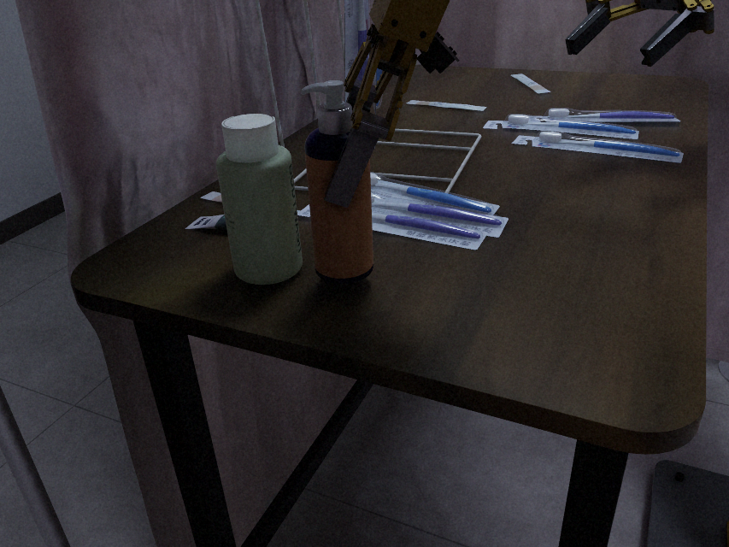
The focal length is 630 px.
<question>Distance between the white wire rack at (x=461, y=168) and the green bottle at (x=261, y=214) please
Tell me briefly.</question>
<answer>Looks like 14.2 inches.</answer>
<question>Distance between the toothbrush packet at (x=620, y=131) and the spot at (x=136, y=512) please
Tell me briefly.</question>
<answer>Looks like 45.6 inches.</answer>
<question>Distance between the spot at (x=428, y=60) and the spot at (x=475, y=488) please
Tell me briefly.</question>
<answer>Looks like 40.7 inches.</answer>
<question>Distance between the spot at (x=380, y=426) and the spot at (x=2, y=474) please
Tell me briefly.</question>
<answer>Looks like 33.7 inches.</answer>
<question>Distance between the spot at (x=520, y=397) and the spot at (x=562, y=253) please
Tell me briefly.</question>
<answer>Looks like 9.1 inches.</answer>
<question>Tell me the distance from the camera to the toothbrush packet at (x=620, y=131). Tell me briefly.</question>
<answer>37.2 inches from the camera.</answer>
